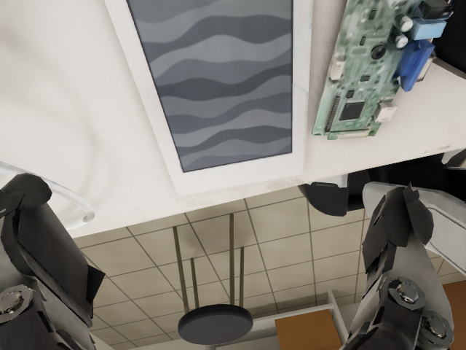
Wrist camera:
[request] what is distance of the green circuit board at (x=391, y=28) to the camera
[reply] 17.0 cm, roughly.
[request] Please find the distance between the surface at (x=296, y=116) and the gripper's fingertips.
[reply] Something like 10.6 cm.
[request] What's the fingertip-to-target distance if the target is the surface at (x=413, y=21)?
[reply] 14.2 cm in a straight line.
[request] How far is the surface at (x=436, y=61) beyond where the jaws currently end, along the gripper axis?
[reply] Roughly 8.0 cm.
